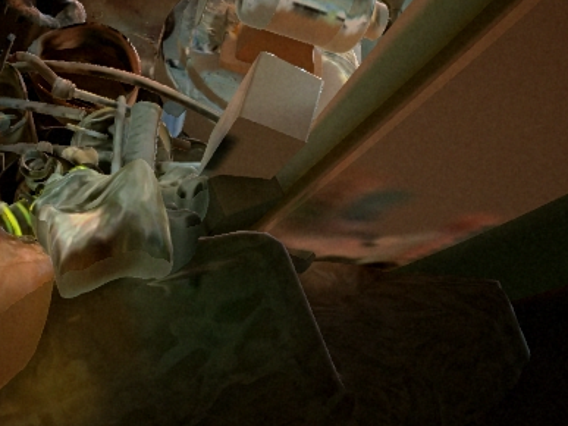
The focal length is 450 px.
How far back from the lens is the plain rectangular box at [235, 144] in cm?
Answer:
41.0cm.
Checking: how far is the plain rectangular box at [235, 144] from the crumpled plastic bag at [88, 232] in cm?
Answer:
15.6cm.
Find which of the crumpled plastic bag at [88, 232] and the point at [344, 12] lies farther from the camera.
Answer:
The point at [344, 12].
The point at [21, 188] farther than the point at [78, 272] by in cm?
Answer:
12.9cm.
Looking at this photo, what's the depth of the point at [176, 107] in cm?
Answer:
72.1cm.
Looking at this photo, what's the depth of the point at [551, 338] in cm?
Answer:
59.3cm.
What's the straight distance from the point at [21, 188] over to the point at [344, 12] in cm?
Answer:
51.8cm.
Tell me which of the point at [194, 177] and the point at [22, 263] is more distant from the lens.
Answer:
The point at [194, 177].
